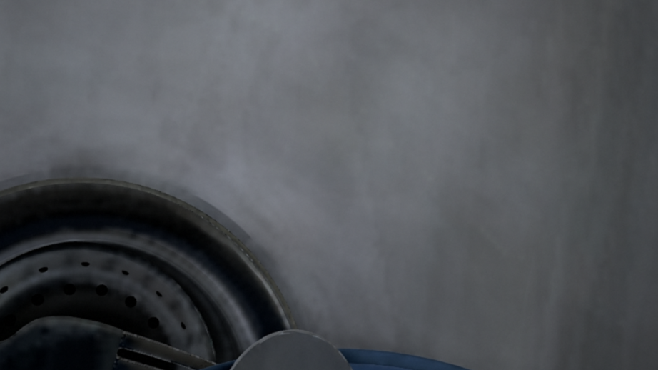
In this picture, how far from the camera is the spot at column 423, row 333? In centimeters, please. 22.3
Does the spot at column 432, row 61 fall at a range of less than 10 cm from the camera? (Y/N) N
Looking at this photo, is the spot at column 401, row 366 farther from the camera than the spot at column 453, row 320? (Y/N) N
